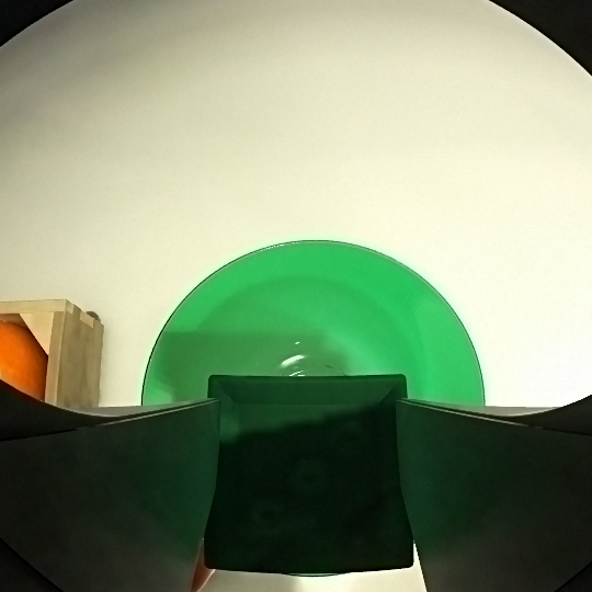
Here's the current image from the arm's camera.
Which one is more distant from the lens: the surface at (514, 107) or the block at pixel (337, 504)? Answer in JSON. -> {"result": "surface at (514, 107)"}
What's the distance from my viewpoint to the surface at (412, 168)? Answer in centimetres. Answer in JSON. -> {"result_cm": 31.1}
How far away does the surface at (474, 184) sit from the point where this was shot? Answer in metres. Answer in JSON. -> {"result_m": 0.304}
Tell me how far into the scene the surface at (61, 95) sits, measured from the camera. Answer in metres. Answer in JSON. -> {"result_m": 0.369}
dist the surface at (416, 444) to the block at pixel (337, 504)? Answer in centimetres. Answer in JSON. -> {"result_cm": 3.0}
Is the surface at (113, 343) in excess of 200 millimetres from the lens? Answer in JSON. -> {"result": true}
